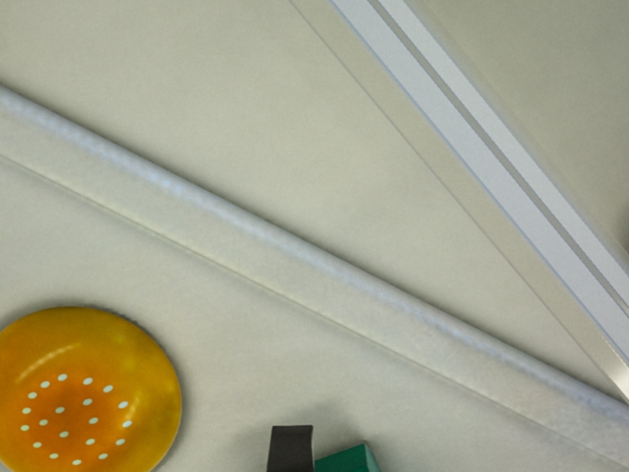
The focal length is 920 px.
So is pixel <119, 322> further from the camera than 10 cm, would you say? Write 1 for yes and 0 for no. 1
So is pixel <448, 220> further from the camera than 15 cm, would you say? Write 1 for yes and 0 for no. 1
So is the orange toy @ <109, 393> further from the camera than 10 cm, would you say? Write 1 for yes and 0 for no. 1
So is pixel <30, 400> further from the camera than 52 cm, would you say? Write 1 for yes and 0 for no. 0
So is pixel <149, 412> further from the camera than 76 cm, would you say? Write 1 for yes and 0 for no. 0
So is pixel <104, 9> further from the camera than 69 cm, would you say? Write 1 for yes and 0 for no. 0
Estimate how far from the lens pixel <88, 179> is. 29.1 cm
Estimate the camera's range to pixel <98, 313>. 30.6 cm
